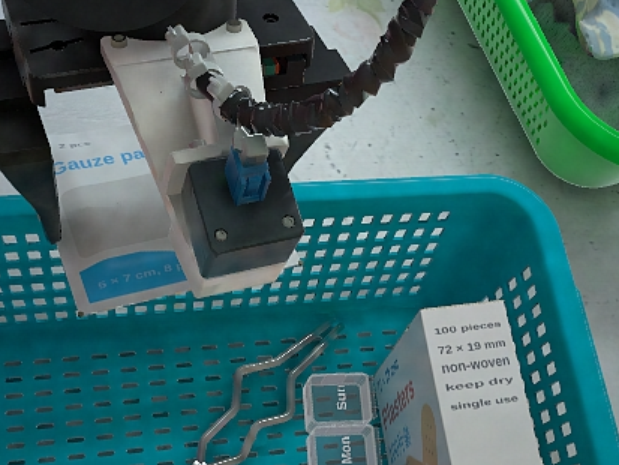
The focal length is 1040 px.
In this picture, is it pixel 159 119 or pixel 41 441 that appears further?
pixel 41 441

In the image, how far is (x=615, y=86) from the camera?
685 mm

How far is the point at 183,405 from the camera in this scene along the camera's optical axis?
56.7cm

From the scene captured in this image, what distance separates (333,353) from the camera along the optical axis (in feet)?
1.956

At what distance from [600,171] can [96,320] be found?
0.317 m

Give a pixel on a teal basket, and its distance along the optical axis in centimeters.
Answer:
[517,227], 54.9 centimeters

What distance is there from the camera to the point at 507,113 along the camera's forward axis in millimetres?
700

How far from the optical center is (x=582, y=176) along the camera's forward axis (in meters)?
0.654

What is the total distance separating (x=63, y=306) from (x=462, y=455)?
0.225m

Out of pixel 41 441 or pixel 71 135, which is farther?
pixel 41 441

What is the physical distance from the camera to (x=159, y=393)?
0.568 meters

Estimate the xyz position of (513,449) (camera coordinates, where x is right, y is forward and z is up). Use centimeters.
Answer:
(9.5, 48.1, -10.1)

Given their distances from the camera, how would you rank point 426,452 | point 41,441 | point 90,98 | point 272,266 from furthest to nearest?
point 90,98 → point 41,441 → point 426,452 → point 272,266

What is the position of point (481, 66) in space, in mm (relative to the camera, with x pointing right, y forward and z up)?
(119, 713, 114)

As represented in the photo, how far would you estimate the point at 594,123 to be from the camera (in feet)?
1.908

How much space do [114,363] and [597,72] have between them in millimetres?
366

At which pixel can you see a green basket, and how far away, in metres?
[565,146], 0.635 metres

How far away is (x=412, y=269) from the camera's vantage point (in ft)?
1.925

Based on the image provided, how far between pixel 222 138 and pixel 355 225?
0.769 ft
